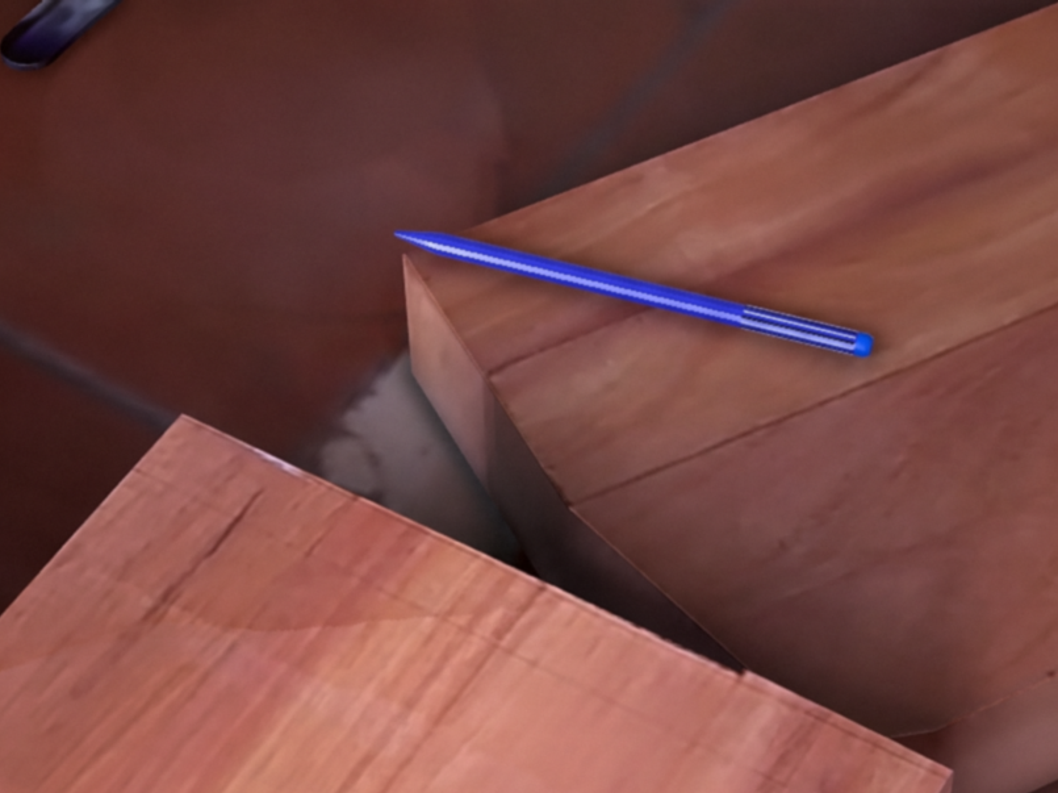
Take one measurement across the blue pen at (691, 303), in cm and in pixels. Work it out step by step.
Actual size ≈ 14.3 cm
Edges: (394, 233), (872, 347)
Size in pixels = √((872 − 394)² + (347 − 233)²) = 491 px
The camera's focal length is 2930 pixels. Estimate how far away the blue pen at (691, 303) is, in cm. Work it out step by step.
Distance = focal length × actual size / size in pixels = 2930 × 14.3 / 491 = 85.3 cm
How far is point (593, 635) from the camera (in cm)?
68.9
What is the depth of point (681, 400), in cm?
81.2
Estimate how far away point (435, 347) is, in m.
0.856
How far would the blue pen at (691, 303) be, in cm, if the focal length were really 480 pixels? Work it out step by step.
Distance = focal length × actual size / size in pixels = 480 × 14.3 / 491 = 14.0 cm
